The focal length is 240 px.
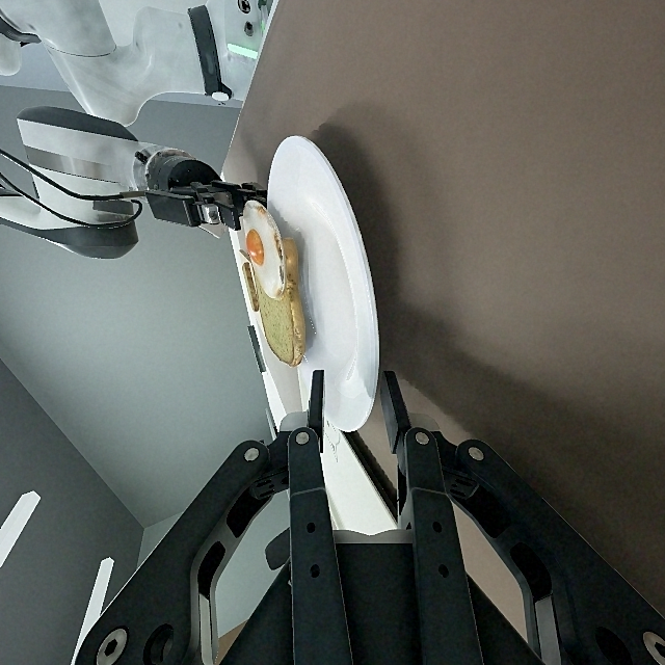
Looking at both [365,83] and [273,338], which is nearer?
[365,83]

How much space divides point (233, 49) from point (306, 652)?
2.547 feet

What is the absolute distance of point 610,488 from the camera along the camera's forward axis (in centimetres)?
6.9

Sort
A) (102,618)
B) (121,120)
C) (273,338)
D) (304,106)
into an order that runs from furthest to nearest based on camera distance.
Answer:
(121,120) → (273,338) → (304,106) → (102,618)

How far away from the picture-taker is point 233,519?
0.298 ft

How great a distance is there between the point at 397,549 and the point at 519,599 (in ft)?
0.320

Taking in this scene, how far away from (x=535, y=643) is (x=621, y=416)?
6.6 cm

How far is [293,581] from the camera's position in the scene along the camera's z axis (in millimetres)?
58

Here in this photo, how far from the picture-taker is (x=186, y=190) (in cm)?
27.7

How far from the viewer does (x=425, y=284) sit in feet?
0.375

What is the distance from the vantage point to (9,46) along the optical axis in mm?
391

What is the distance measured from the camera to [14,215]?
324 mm

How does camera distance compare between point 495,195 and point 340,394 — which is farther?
point 340,394

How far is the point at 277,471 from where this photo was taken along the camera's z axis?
90mm

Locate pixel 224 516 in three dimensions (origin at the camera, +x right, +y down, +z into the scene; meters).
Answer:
(-0.034, 0.058, 0.075)

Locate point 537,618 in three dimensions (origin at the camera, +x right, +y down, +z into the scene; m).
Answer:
(0.057, 0.080, 0.067)

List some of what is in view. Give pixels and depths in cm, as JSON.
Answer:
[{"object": "bread slice", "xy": [289, 345], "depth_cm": 26.8}, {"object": "white fried egg", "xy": [254, 221], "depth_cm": 24.4}]

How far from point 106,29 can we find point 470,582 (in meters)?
0.829
